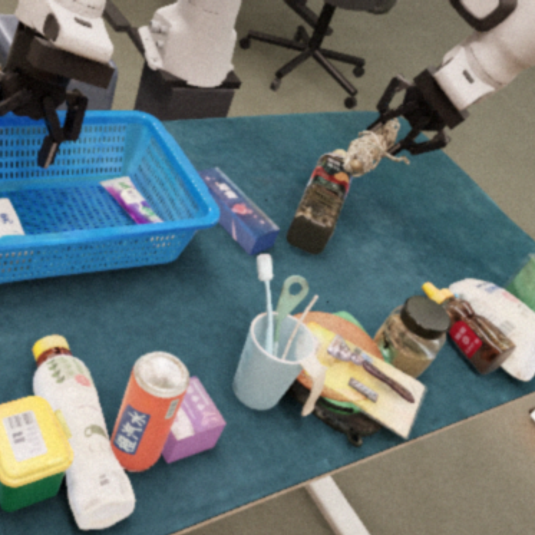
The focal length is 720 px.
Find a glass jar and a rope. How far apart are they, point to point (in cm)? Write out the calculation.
Glass jar: at (415, 349), depth ≈ 93.9 cm
Rope: at (369, 152), depth ≈ 111.2 cm
Offset in the image plane ≈ 29.6 cm
Depth offset = 111.2 - 93.9 = 17.3 cm
Straight-line distance = √(offset in the image plane² + depth offset²) = √(29.6² + 17.3²) = 34.3 cm
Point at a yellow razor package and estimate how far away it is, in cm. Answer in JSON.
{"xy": [380, 380], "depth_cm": 91.6}
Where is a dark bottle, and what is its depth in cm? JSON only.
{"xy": [316, 235], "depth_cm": 110.2}
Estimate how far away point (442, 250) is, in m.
1.247
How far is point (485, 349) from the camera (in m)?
1.016
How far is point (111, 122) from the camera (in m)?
1.064
